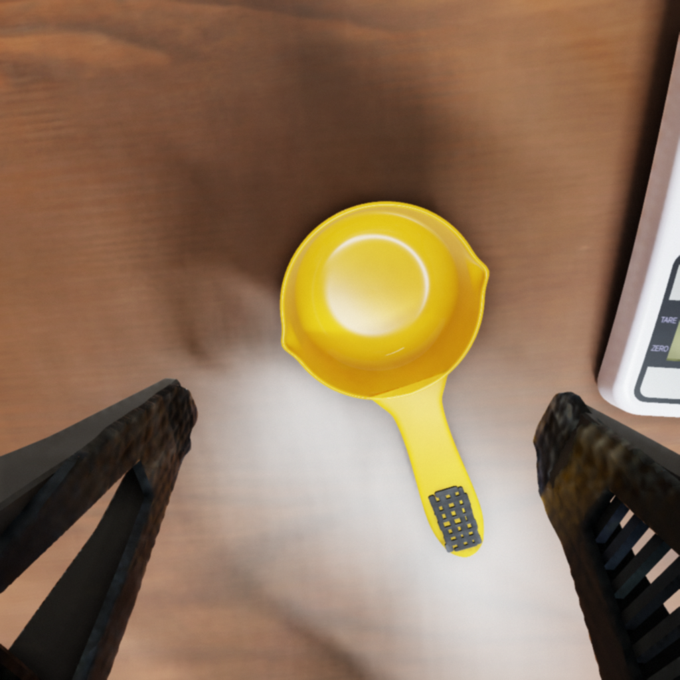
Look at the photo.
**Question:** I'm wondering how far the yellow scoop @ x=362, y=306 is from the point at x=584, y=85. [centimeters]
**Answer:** roughly 11 centimeters

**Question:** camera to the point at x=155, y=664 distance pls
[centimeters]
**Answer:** roughly 19 centimeters

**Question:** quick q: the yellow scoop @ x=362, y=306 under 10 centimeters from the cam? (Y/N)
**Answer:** N

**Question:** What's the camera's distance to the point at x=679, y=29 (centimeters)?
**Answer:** roughly 14 centimeters

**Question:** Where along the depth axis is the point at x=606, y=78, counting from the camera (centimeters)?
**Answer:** roughly 14 centimeters

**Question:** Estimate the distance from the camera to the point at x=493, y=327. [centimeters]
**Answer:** roughly 16 centimeters

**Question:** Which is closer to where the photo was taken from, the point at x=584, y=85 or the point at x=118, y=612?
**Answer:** the point at x=118, y=612

